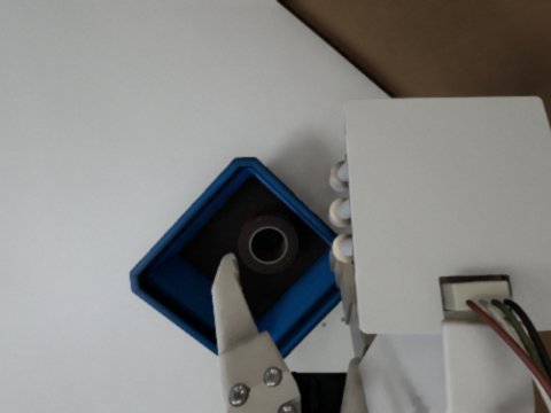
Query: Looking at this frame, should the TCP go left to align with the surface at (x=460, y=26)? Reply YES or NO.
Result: NO
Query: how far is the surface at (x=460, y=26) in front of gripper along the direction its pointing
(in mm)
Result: about 33 mm
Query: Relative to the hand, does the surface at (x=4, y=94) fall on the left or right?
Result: left
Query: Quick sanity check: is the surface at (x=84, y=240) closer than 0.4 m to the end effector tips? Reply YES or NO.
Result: YES
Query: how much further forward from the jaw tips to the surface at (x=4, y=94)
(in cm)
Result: about 9.1 cm
